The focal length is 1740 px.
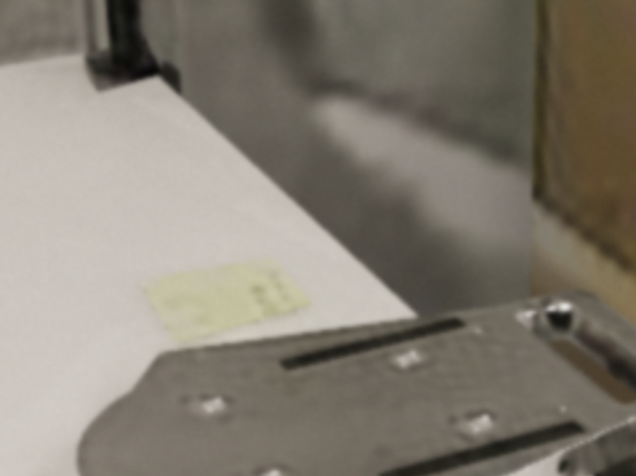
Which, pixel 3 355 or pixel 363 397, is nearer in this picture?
pixel 363 397

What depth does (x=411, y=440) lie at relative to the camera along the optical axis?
2.458 ft

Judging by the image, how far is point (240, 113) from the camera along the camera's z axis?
4.971 ft

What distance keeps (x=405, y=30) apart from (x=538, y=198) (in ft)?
0.65

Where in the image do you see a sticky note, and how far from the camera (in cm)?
[259, 285], 93.6 cm

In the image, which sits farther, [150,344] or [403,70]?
[403,70]

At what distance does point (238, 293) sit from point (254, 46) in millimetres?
601

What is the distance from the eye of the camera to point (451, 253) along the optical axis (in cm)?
166.1

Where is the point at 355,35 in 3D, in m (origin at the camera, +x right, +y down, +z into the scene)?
(0.033, -0.178, 1.532)

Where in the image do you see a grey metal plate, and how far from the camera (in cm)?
(248, 464), 73.7 cm

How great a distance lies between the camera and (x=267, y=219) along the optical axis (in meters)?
1.02

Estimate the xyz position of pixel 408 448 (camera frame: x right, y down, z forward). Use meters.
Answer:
(0.039, 0.090, 0.743)

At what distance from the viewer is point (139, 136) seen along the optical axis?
1154mm

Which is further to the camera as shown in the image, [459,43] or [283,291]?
[459,43]

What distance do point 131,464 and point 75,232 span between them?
29.8 cm

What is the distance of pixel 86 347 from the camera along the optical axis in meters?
0.89

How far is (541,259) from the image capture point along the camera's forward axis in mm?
1499

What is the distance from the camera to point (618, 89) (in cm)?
132.3

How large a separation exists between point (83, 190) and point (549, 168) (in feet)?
1.67
